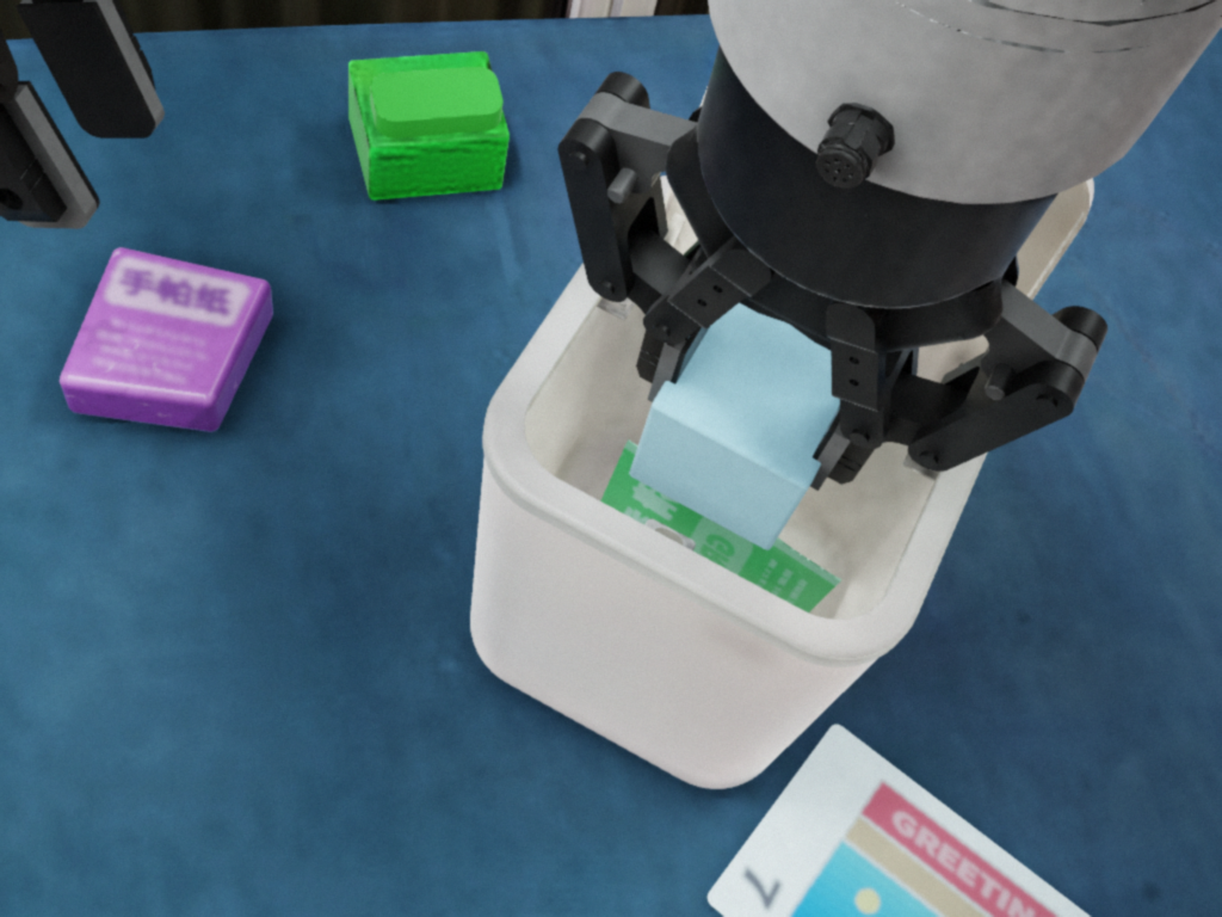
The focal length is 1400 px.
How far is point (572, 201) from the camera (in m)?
0.35
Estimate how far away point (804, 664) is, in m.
0.40
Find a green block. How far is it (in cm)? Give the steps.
Pixel: (458, 114)
Edges: (422, 54), (434, 194)
Apparent size = √((434 - 422)² + (194 - 54)²) = 141 px
Actual size ≈ 6.3 cm
Depth = focal length × actual size / apparent size = 1400 × 6.3 / 141 = 62.6 cm
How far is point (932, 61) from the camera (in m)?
0.21
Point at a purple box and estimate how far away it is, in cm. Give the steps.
Pixel: (191, 358)
Edges: (81, 326), (249, 364)
Apparent size = √((249 - 81)² + (364 - 326)²) = 172 px
Actual size ≈ 6.7 cm
Depth = focal length × actual size / apparent size = 1400 × 6.7 / 172 = 54.5 cm
